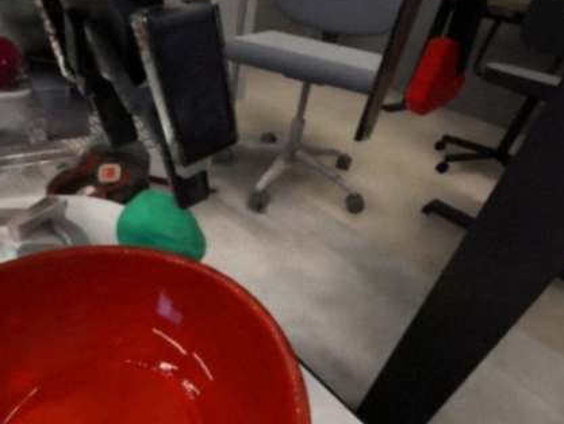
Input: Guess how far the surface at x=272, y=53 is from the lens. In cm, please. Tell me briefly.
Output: The camera is 107.5 cm from the surface at x=272, y=53.
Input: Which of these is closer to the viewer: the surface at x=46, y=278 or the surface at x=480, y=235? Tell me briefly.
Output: Pretty sure it's the surface at x=46, y=278.
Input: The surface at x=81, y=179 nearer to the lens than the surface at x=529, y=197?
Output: No
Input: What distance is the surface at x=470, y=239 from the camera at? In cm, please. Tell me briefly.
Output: Close to 35.7 cm.
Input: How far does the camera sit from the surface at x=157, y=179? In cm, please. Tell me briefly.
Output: Close to 124.5 cm.
